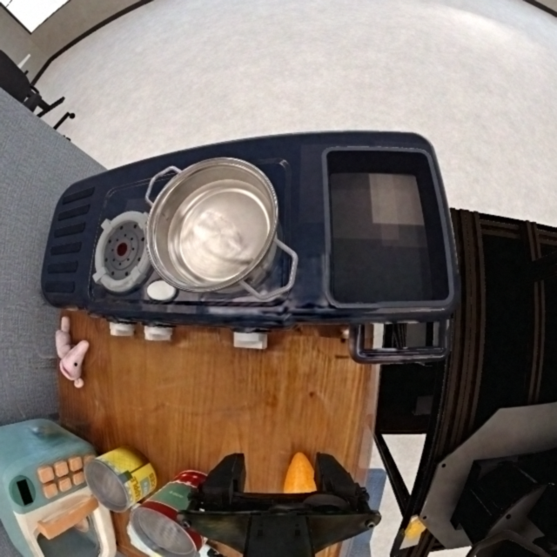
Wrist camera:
- I need to know if the white stove button at (158, 291) is closer than 50 cm to the camera. Write 1 for yes and 0 for no.
- 1
- I need to know if the silver pot at (204, 210) is closer than 9 cm to the camera. Write 1 for yes and 0 for no.
- 0
- I need to know if the pink plush toy at (74, 356) is closer than 20 cm to the camera. Write 1 for yes and 0 for no.
- 0
- I need to know if the stove knob at (238, 341) is closer than 10 cm to the camera. Write 1 for yes and 0 for no.
- 0
- I need to know if pixel (191, 395) is closer than 15 cm to the camera. Write 1 for yes and 0 for no.
- 0
